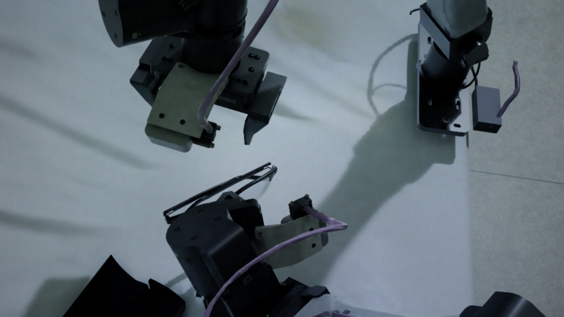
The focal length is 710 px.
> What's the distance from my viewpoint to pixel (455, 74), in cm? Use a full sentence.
Pixel (455, 74) sits 95.5 cm from the camera.
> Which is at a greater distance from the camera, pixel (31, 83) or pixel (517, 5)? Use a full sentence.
Ranking pixel (31, 83) and pixel (517, 5) by depth, the farther comes out as pixel (517, 5).
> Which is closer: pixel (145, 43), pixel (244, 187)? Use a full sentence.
Between pixel (145, 43) and pixel (244, 187), the one more in the foreground is pixel (244, 187).
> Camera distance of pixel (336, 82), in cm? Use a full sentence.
The estimated depth of pixel (336, 82) from the camera is 102.0 cm.
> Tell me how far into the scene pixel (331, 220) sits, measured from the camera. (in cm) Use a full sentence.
Pixel (331, 220) sits 68.0 cm from the camera.
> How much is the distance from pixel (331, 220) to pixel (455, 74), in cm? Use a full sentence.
In the real scene, pixel (331, 220) and pixel (455, 74) are separated by 37.5 cm, point to point.
